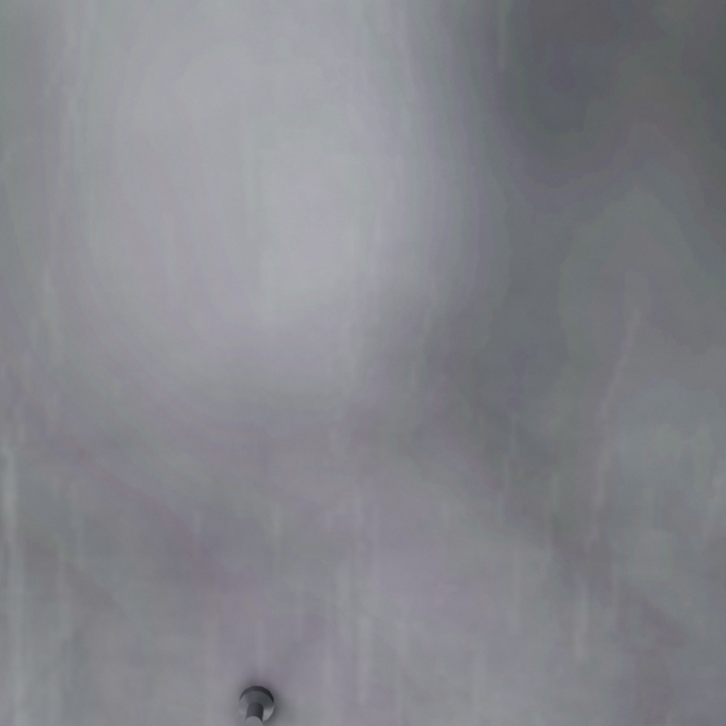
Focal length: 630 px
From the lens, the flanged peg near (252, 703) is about 0.142 meters away.
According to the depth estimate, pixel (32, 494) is 0.137 meters from the camera.
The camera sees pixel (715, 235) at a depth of 0.141 meters.
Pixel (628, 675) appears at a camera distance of 0.151 meters.
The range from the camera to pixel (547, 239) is 0.139 meters.
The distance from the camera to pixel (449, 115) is 0.135 meters.
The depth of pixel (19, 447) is 0.135 meters.
